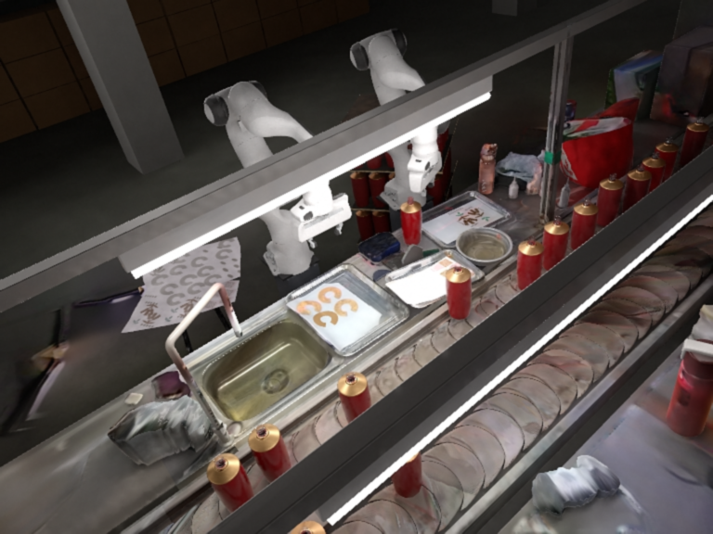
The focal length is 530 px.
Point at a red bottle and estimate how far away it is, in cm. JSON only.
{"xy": [226, 483], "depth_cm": 121.7}
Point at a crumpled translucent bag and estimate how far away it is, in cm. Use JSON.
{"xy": [144, 442], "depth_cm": 144.6}
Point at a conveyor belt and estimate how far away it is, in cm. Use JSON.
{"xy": [441, 479], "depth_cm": 132.8}
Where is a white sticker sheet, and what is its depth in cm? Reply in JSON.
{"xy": [310, 304], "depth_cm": 191.3}
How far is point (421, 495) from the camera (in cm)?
130.3
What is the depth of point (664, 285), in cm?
174.1
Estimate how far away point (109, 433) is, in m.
1.436
